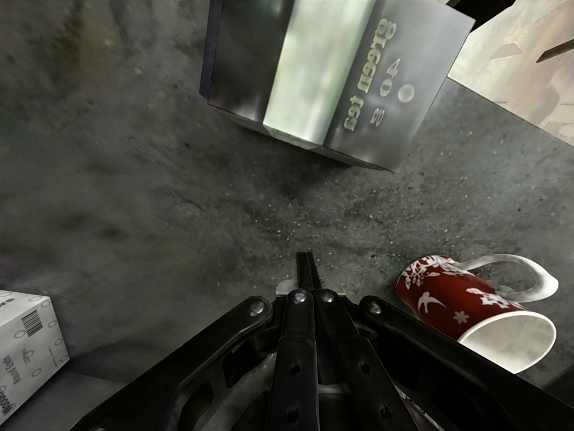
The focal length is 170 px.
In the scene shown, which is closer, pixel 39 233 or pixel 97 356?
pixel 39 233

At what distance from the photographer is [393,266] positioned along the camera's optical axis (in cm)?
24.4

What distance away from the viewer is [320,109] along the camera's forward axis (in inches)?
4.17

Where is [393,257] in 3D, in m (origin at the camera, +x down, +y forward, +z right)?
(0.058, 0.239, 0.146)

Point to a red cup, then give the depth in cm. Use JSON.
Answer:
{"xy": [498, 337], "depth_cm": 19.8}

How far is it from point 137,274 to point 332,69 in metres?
0.328

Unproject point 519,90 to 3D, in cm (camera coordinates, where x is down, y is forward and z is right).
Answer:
(-65.0, 90.8, 121.5)

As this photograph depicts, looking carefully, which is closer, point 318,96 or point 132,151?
point 318,96

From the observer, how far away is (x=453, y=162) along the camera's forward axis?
7.79 inches

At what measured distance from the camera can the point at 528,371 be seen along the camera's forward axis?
322 millimetres

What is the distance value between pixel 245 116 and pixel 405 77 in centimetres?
9.7

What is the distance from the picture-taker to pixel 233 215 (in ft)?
0.717

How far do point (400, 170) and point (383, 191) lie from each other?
28mm

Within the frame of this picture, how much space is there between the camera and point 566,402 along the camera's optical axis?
314mm

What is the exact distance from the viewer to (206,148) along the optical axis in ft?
0.631

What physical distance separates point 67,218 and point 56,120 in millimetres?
115

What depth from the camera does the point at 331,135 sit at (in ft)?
0.364

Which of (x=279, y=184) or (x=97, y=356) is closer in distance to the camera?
(x=279, y=184)
